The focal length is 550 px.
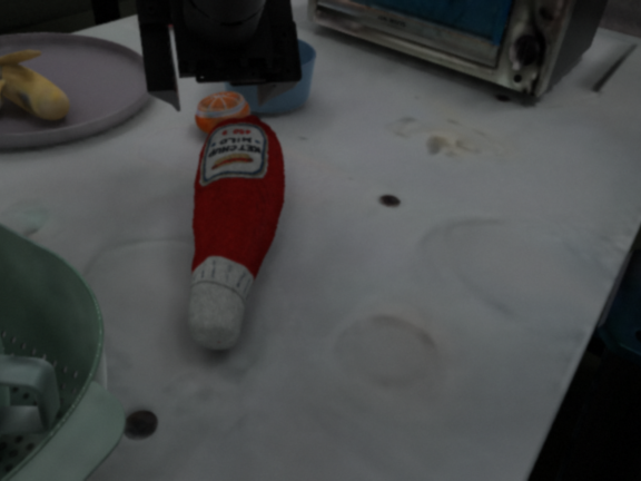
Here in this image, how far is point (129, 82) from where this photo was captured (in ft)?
2.209

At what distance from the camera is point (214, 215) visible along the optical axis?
1.338 feet

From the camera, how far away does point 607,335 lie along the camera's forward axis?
41.0 centimetres

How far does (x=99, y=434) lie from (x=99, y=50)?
0.645 m

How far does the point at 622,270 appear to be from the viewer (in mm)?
473

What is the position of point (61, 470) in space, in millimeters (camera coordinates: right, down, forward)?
(-99, 88, 212)

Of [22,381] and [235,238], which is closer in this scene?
[22,381]

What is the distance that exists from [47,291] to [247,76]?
0.221 meters

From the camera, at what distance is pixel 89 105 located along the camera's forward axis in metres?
0.624

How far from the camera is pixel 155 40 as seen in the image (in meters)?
0.439

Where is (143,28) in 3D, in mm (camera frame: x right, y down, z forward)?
(-140, -167, 436)

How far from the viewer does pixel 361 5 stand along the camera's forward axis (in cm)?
79.1

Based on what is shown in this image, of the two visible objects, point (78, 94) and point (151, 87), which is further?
point (78, 94)

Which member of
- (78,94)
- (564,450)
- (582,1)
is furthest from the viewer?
(564,450)

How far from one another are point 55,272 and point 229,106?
313mm

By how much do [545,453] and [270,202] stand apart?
809mm

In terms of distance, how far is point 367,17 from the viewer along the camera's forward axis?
2.604 feet

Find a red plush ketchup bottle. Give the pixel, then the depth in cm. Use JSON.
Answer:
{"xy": [229, 264], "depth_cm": 38.1}
